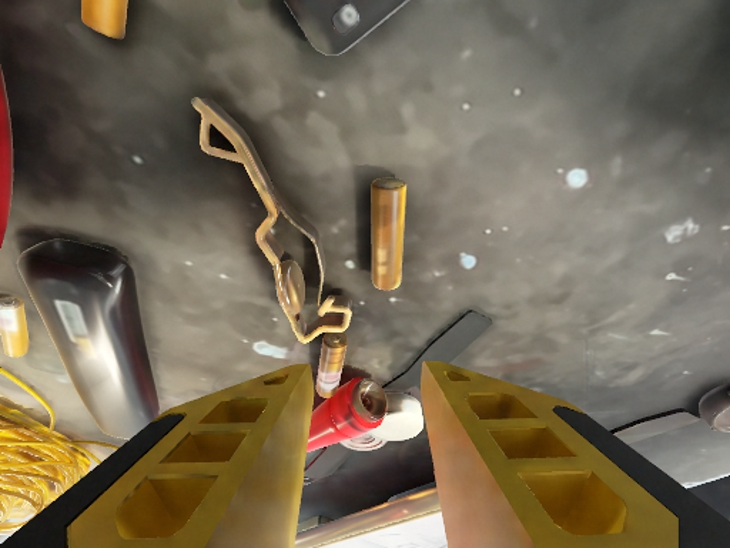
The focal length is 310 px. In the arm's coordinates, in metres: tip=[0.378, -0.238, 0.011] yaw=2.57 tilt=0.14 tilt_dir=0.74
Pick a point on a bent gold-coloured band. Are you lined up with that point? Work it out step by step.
Bent gold-coloured band: at (291, 283)
Going straight down, the gripper lands at: (367, 253)
Gap right in the picture: about -0.034 m
Gap up in the picture: about -0.003 m
Picture right, in the arm's axes = (cos(yaw), sin(yaw)) = (cos(2.57), sin(2.57)) = (-0.841, 0.541)
Picture up, in the arm's axes = (-sin(yaw), cos(yaw)) = (-0.541, -0.841)
Move = gap right * picture right + gap up * picture up = -0.034 * (-0.841, 0.541) + (-0.003) * (-0.541, -0.841) = (0.030, -0.016) m
Target = tip + move = (0.378, -0.238) + (0.030, -0.016) = (0.408, -0.254) m
Length of the move = sqrt(0.030^2 + (-0.016)^2) = 0.034 m
Lined up (within 0.02 m)? 0.034 >= 0.02, so no
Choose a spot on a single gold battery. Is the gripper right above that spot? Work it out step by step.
Single gold battery: at (387, 274)
Going straight down, the gripper lands at: (367, 253)
Gap right in the picture: about 0.008 m
Gap up in the picture: about -0.002 m
Picture right, in the arm's axes = (cos(yaw), sin(yaw)) = (cos(2.57), sin(2.57)) = (-0.841, 0.541)
Picture up, in the arm's axes = (-sin(yaw), cos(yaw)) = (-0.541, -0.841)
Move = gap right * picture right + gap up * picture up = 0.008 * (-0.841, 0.541) + (-0.002) * (-0.541, -0.841) = (-0.006, 0.006) m
Target = tip + move = (0.378, -0.238) + (-0.006, 0.006) = (0.372, -0.232) m
Length of the move = sqrt((-0.006)^2 + 0.006^2) = 0.008 m
Lined up (within 0.02 m)? 0.008 < 0.02, so yes
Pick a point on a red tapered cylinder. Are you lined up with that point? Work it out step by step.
Red tapered cylinder: at (341, 413)
Going straight down, the gripper lands at: (367, 253)
Gap right in the picture: about -0.018 m
Gap up in the picture: about -0.096 m
Picture right, in the arm's axes = (cos(yaw), sin(yaw)) = (cos(2.57), sin(2.57)) = (-0.841, 0.541)
Picture up, in the arm's axes = (-sin(yaw), cos(yaw)) = (-0.541, -0.841)
Move = gap right * picture right + gap up * picture up = -0.018 * (-0.841, 0.541) + (-0.096) * (-0.541, -0.841) = (0.067, 0.071) m
Target = tip + move = (0.378, -0.238) + (0.067, 0.071) = (0.445, -0.167) m
Length of the move = sqrt(0.067^2 + 0.071^2) = 0.098 m
Lined up (within 0.02 m)? 0.098 >= 0.02, so no
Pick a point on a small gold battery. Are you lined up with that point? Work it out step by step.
Small gold battery: at (19, 340)
Going straight down, the gripper lands at: (367, 253)
Gap right in the picture: about -0.204 m
Gap up in the picture: about -0.052 m
Picture right, in the arm's axes = (cos(yaw), sin(yaw)) = (cos(2.57), sin(2.57)) = (-0.841, 0.541)
Picture up, in the arm's axes = (-sin(yaw), cos(yaw)) = (-0.541, -0.841)
Move = gap right * picture right + gap up * picture up = -0.204 * (-0.841, 0.541) + (-0.052) * (-0.541, -0.841) = (0.200, -0.067) m
Target = tip + move = (0.378, -0.238) + (0.200, -0.067) = (0.578, -0.305) m
Length of the move = sqrt(0.200^2 + (-0.067)^2) = 0.211 m
Lined up (within 0.02 m)? 0.211 >= 0.02, so no
